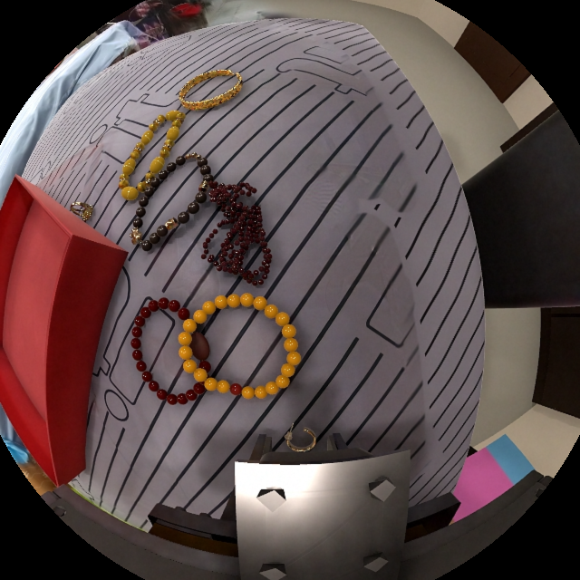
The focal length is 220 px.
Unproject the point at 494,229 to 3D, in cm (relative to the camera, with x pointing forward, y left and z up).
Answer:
(15.9, -21.4, 6.3)

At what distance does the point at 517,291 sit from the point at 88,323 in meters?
0.36

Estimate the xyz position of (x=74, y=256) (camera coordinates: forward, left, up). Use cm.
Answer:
(7.9, 11.6, 1.8)

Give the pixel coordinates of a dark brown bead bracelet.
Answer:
(204,185)

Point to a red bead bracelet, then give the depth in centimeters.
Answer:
[160, 395], 11.4 centimeters

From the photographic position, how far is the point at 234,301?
119 millimetres

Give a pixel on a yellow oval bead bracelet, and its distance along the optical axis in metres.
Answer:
(172, 114), 0.129 metres

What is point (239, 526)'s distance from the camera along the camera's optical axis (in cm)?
1.9

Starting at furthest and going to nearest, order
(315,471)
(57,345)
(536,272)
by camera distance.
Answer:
(536,272)
(57,345)
(315,471)

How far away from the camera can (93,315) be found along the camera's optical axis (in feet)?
0.36

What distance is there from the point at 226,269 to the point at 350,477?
108 millimetres

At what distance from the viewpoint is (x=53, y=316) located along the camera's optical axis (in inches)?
2.87

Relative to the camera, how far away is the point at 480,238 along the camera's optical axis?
0.18 meters

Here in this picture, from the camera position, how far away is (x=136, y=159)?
128 millimetres

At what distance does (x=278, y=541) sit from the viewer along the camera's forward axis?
1.8 centimetres

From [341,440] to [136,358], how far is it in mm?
133

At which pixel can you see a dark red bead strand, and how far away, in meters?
[222,188], 0.119 meters

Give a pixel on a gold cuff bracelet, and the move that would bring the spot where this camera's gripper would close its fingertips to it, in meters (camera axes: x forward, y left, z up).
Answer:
(233, 90), offset (0.023, 0.052, 0.254)

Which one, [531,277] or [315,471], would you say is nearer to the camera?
[315,471]

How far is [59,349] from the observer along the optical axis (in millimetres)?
80

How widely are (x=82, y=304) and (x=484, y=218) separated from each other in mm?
361

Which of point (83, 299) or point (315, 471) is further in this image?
point (83, 299)
